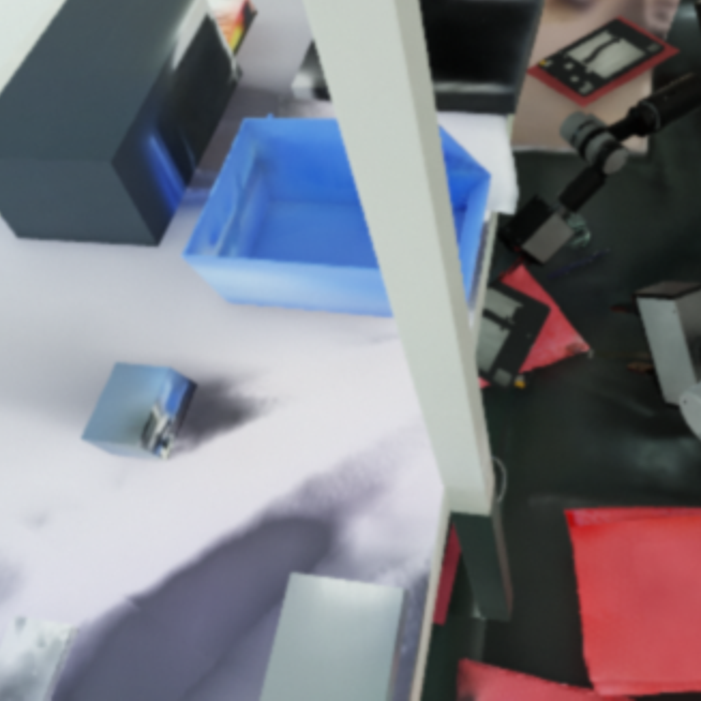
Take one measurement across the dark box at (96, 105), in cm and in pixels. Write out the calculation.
Real size: about 25.4 cm
Edges: (26, 56), (192, 174)
Apparent size = sqrt((192 - 26)^2 + (174 - 56)^2) = 204 px
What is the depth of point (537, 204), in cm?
126.1
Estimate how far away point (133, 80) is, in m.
0.956
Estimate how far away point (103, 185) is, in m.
0.905
